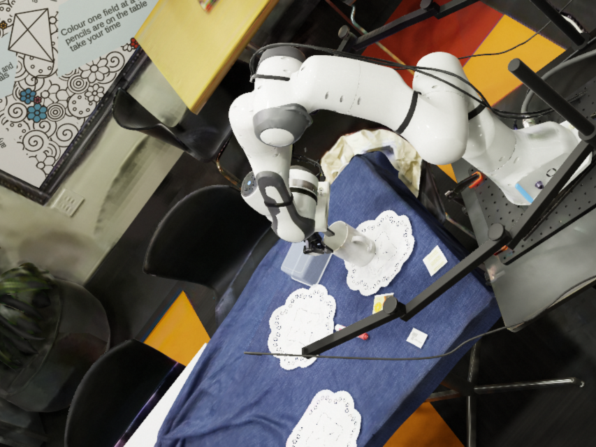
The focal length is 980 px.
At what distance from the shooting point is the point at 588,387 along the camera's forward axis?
2900mm

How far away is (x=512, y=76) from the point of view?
3.640m

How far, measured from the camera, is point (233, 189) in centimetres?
327.3

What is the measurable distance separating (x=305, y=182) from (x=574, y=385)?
1.179m

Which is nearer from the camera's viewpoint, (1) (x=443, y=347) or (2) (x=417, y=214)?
(1) (x=443, y=347)

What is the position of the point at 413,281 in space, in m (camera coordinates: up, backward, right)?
(-0.149, -2.539, 0.298)

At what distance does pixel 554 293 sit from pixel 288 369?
91.3 cm

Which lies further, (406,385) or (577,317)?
(577,317)

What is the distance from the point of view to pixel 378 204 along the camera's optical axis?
2757mm

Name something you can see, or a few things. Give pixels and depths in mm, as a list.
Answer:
- cream square packet (437, 259): 2501 mm
- white doily (340, 420): 2522 mm

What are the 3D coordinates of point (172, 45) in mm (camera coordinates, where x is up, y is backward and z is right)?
(736, -4055, -516)

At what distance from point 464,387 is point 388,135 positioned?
0.821 meters

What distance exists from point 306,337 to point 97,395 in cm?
100.2

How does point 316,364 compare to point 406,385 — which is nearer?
point 406,385

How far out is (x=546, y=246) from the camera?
84.65 inches

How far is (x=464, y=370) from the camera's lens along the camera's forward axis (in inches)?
128.02

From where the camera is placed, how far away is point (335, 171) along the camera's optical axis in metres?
3.216

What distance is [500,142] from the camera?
205.0cm
